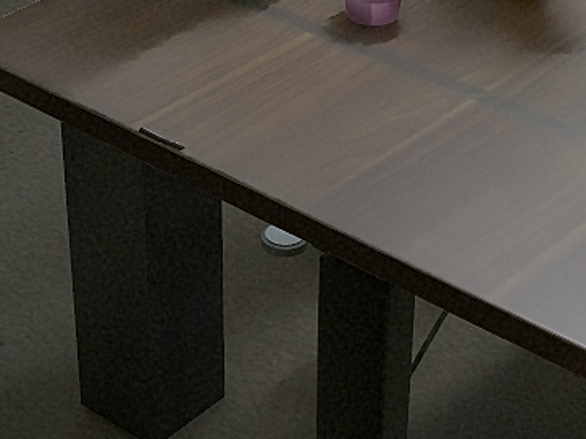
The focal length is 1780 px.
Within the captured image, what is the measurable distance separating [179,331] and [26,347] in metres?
0.335

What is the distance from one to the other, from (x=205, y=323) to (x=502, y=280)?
46.34 inches

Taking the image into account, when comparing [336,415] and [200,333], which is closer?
[336,415]

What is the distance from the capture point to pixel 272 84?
1461 mm

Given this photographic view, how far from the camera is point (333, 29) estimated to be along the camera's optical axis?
1542mm

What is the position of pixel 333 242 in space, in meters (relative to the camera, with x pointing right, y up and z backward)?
(0.029, -0.017, -1.295)

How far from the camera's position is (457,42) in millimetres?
1525

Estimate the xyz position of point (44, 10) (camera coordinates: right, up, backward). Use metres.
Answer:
(-0.217, 0.183, -1.565)

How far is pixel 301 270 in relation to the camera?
274.0 centimetres

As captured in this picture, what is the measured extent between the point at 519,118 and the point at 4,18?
461mm

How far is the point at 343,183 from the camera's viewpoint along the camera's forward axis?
1.338 meters

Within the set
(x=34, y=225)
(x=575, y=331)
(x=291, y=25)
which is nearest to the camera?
(x=575, y=331)

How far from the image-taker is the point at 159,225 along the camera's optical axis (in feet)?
7.274

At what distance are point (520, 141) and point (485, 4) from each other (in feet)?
0.773

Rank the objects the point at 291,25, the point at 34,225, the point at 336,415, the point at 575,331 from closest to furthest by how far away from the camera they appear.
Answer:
the point at 575,331, the point at 336,415, the point at 291,25, the point at 34,225

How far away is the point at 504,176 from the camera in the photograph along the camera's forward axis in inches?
53.06

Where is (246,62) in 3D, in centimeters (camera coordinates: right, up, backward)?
(-3.9, 13.2, -149.2)

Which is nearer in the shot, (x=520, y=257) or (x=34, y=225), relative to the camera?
(x=520, y=257)

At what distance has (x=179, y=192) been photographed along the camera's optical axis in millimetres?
2226

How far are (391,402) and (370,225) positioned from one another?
0.550ft

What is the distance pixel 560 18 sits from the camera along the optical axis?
5.133ft

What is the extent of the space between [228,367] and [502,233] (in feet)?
4.255
